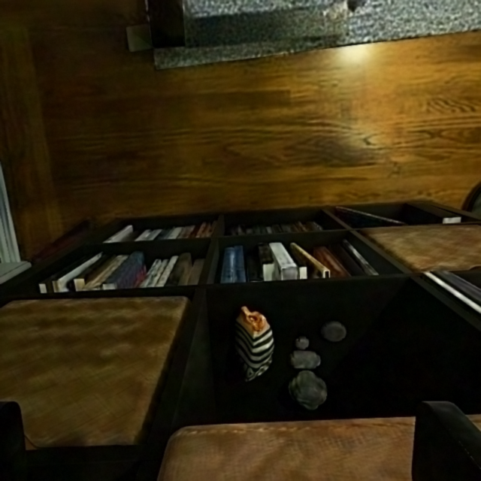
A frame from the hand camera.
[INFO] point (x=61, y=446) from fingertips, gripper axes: left 0.143 metres, down 0.157 metres, forward 0.192 metres
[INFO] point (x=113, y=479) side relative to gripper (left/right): left
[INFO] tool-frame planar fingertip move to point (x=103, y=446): left 0.108 metres, down 0.156 metres
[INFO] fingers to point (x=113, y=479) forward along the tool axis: 0.165 metres
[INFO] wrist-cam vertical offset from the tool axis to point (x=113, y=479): down 0.164 metres
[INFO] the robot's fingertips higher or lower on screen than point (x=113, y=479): higher
